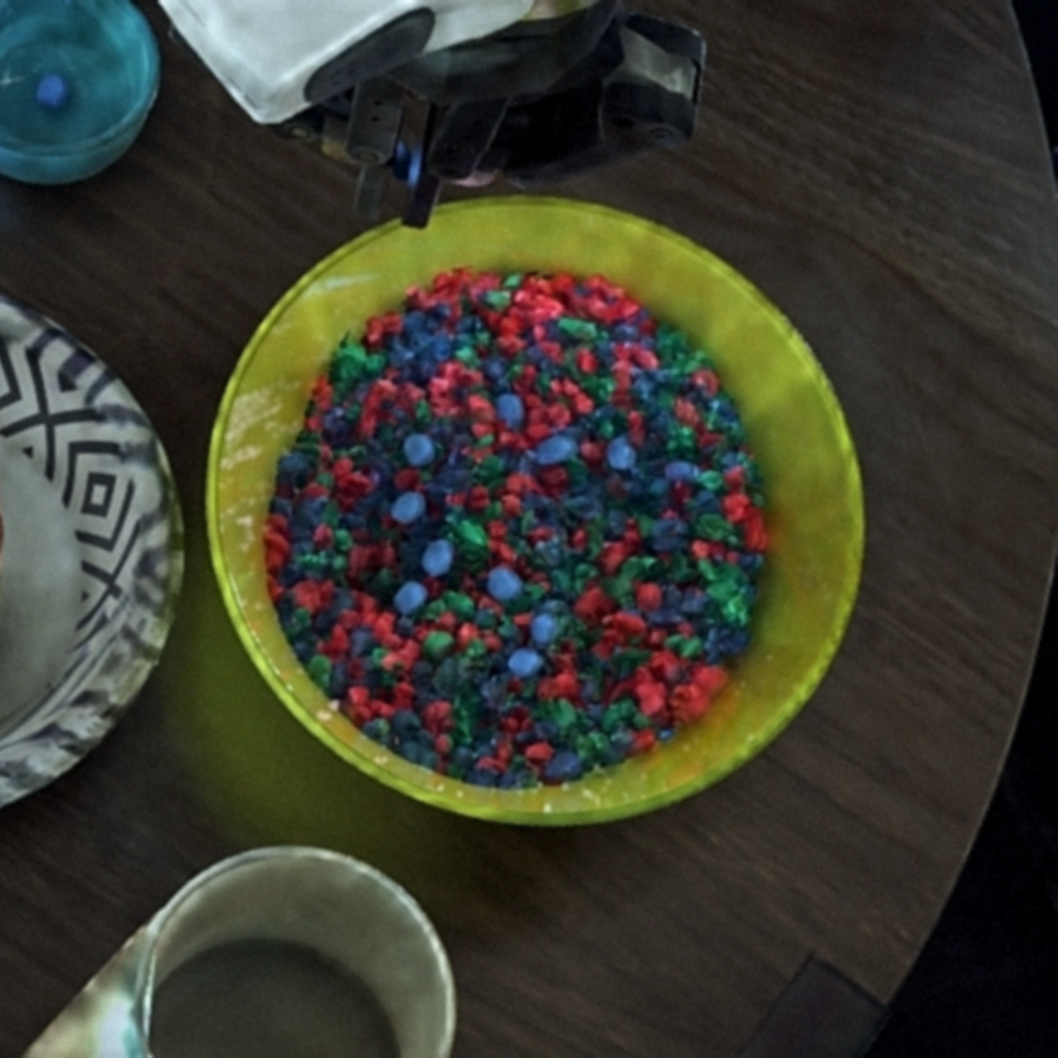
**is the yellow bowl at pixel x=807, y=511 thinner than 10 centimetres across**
No

